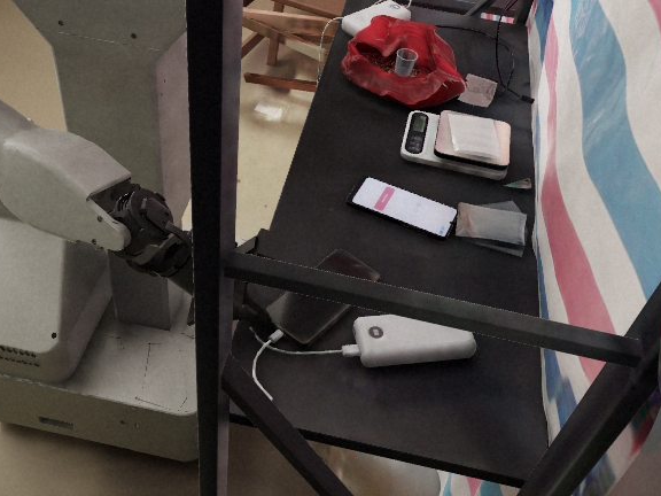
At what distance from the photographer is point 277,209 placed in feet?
3.554

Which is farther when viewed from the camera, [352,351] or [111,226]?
[352,351]

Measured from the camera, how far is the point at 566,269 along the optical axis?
2.637ft

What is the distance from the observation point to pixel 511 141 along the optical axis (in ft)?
4.183

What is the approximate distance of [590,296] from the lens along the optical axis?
29.25 inches

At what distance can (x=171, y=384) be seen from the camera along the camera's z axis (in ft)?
4.596

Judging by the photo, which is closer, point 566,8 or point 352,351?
point 352,351

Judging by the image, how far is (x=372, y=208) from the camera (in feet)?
3.594

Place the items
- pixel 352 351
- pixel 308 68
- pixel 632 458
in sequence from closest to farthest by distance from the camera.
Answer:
pixel 632 458 < pixel 352 351 < pixel 308 68

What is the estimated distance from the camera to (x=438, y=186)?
1166 millimetres

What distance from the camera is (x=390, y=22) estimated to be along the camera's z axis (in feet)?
4.347

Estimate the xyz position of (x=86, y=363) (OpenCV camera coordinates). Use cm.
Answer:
(-49.1, 23.2, 140.9)

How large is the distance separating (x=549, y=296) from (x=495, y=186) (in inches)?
13.86

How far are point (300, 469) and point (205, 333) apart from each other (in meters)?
0.254

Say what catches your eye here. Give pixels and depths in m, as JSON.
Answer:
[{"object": "digital kitchen scale", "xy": [430, 131], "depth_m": 1.242}, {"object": "phone", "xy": [422, 216], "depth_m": 1.096}]

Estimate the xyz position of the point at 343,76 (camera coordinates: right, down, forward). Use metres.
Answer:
(0.025, -0.328, 1.362)

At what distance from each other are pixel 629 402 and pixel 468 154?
65.0 centimetres

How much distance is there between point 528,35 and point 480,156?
536 mm
